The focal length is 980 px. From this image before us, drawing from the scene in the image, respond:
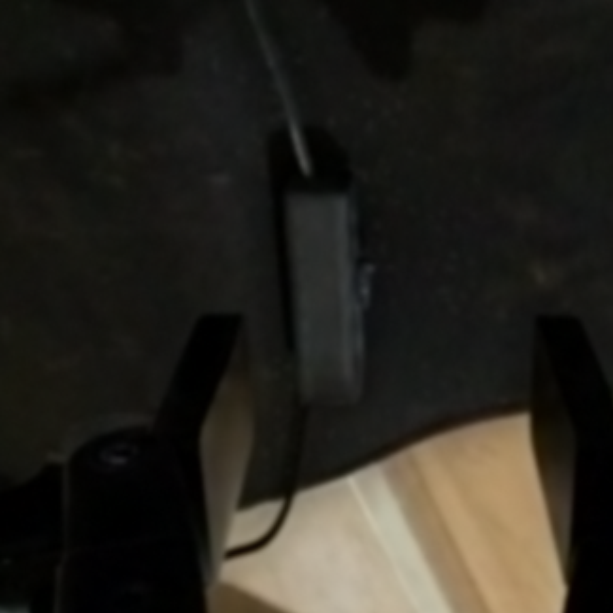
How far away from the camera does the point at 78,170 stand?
9.86 inches

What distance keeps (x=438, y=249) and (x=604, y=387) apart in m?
0.123

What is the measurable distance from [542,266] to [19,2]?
0.140m

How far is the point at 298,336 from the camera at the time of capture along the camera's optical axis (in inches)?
9.26

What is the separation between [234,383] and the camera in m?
0.138

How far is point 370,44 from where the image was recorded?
0.734 feet

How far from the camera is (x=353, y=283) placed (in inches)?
9.02

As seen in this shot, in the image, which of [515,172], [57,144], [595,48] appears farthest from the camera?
[57,144]

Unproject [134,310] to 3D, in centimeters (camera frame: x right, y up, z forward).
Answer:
(-4.5, -0.1, 26.6)

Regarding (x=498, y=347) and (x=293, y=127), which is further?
(x=498, y=347)

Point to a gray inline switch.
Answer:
(336, 338)

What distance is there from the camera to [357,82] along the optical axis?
0.753 ft

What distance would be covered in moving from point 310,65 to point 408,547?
146 mm

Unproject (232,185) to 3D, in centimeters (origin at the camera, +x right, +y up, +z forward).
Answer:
(-1.8, 3.0, 24.2)

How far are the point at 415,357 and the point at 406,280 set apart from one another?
22 millimetres

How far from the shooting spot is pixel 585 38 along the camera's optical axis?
203mm

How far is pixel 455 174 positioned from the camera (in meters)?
0.232
